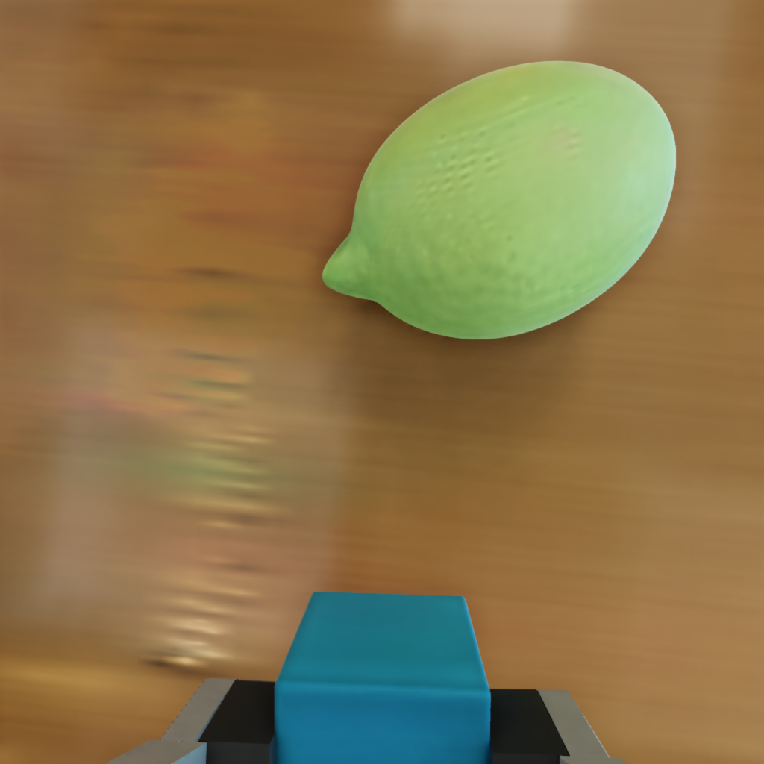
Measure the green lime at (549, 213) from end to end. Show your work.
Real span ≈ 4.6 cm
Opposite edges: (385, 140), (640, 255)
Span in the image = √((640 - 385)² + (255 - 140)²) = 280 px
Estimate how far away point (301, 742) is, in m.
0.063
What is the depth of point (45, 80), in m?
0.117
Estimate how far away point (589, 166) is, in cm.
6.8
